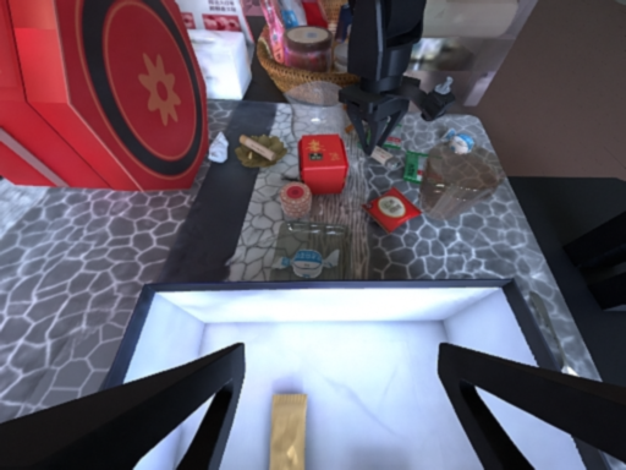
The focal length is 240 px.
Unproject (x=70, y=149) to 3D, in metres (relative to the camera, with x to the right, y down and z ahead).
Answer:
(-0.247, -0.087, 0.244)

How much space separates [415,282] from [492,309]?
8.1 centimetres

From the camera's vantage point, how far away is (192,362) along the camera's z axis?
0.068m

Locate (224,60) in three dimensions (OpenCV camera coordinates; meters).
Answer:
(-0.175, -0.343, 0.471)

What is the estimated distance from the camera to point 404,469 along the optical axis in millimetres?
210

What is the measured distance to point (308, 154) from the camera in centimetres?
35.3

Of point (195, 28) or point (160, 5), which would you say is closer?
point (160, 5)

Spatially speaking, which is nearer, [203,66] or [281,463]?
[281,463]

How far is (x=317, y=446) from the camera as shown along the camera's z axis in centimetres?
21.8

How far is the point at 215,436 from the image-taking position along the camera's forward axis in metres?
0.073

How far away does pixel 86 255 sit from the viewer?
32.6cm

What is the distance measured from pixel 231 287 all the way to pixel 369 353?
169 mm

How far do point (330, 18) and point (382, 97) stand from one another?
0.635 meters

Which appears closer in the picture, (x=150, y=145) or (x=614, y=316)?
(x=150, y=145)

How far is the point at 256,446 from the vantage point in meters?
0.217

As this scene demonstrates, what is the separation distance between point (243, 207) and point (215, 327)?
179mm

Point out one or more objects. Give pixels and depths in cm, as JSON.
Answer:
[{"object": "red snack packet", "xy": [393, 212], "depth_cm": 34.9}, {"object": "gold foil packet", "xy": [292, 452], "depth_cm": 20.1}, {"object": "small red box", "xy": [322, 165], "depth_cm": 34.0}, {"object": "clear cup", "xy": [463, 176], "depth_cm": 34.7}]

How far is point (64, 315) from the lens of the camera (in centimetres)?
28.3
